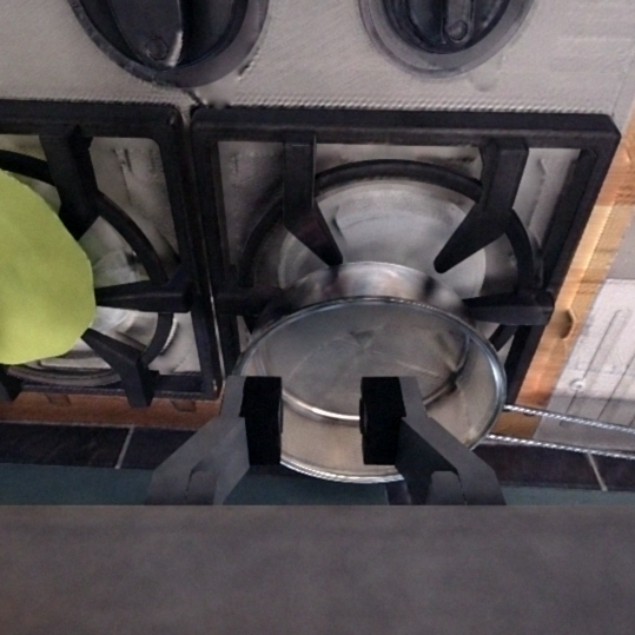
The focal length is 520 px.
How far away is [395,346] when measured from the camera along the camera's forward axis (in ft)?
0.68

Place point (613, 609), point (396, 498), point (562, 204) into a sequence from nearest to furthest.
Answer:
point (613, 609) → point (562, 204) → point (396, 498)

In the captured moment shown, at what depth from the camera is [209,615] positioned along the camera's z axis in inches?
3.10

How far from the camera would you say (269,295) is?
0.20 m

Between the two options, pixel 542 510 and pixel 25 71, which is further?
pixel 25 71

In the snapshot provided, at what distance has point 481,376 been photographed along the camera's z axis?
0.20m

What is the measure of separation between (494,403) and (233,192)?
12.0 centimetres

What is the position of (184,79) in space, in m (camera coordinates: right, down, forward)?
(-0.042, -0.074, 0.161)

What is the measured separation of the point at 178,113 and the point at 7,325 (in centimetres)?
10.8

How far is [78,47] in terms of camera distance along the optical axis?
6.22 inches

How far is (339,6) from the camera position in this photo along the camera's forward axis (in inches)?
5.84

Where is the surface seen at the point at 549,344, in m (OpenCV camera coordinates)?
(0.110, 0.013, 0.247)

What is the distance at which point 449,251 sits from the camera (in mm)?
180

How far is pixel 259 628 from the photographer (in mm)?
77

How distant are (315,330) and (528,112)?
0.10 metres

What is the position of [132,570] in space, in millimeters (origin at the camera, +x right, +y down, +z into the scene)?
(-30, 41, 84)

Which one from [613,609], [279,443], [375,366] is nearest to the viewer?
[613,609]

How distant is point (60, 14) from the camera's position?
0.15 m

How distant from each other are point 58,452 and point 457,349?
0.733 ft

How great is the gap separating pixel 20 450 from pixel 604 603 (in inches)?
11.64

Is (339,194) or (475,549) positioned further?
(339,194)

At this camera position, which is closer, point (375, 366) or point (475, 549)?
point (475, 549)

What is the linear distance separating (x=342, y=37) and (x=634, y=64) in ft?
0.29
